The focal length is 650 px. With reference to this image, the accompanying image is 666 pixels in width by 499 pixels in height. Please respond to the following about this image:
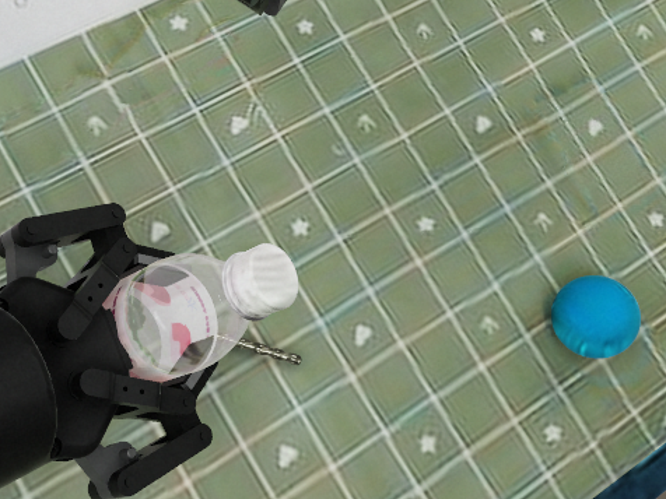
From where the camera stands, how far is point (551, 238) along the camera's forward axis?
1.851 ft

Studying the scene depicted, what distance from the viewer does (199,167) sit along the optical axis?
51.6 cm

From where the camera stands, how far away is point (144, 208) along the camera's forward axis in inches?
19.79

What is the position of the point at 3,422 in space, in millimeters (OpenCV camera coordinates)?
(-120, 63, 236)

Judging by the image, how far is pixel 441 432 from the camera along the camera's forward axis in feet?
1.702

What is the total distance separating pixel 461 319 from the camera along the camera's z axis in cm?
53.7

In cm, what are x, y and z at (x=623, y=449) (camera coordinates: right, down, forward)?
(23.8, 16.4, 54.5)

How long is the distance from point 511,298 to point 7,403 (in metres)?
0.410

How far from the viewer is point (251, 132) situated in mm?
529

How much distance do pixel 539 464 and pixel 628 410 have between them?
93 millimetres

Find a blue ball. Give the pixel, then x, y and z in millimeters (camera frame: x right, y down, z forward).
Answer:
(582, 313), at (189, 49, 501)

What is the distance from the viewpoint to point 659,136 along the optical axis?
602 millimetres

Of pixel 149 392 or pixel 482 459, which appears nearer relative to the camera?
pixel 149 392

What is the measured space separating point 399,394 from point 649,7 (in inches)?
17.32

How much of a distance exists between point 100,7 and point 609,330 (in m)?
0.474

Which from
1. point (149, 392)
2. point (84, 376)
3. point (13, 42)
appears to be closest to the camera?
point (84, 376)

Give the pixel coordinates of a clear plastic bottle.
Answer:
[174,336]

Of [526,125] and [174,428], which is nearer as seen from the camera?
[174,428]

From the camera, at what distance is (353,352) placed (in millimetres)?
516
